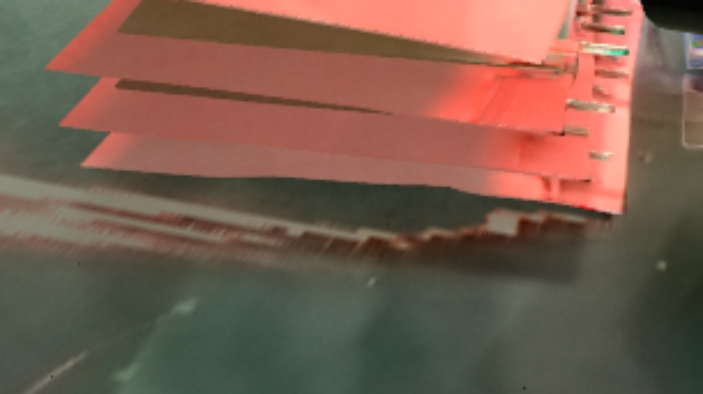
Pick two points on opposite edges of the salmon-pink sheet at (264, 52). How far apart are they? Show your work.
Actual size ~ 28.9 cm
Edge pixels: (84, 29), (569, 93)
Size in the image = sqrt((569 - 84)**2 + (93 - 29)**2) = 489 px
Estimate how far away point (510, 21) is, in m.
0.538
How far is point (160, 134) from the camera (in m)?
0.594
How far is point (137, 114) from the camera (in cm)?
61.2
